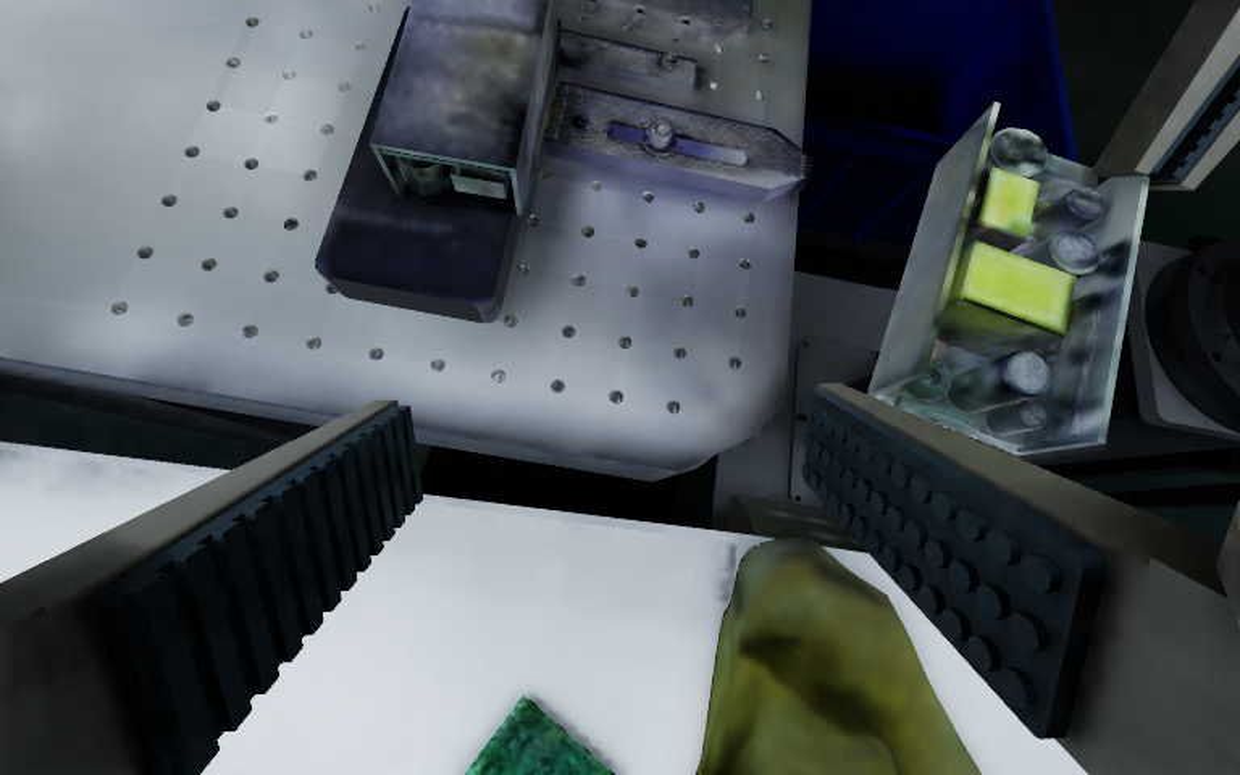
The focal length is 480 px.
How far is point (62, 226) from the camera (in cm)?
19.8
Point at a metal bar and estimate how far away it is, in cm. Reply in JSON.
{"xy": [657, 71], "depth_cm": 24.5}
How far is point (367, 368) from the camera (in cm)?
19.8
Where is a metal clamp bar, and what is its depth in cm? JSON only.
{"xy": [648, 154], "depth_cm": 22.8}
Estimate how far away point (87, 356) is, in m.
0.187
